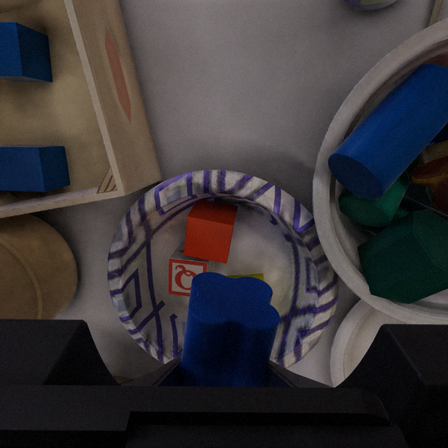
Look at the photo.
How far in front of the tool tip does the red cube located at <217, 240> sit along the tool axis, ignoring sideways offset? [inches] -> 3 inches more.
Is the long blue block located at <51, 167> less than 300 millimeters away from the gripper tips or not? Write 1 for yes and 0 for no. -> 1
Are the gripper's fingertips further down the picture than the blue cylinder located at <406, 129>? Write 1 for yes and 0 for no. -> 1.
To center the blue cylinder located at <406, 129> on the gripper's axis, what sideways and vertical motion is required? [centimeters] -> Shift 8 centimeters right and 10 centimeters up.
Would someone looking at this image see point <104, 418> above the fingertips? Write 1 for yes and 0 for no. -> 0.
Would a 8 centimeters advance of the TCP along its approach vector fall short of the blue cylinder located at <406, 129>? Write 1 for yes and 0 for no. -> 0
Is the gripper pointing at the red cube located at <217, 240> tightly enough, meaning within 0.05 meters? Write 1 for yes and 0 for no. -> 1
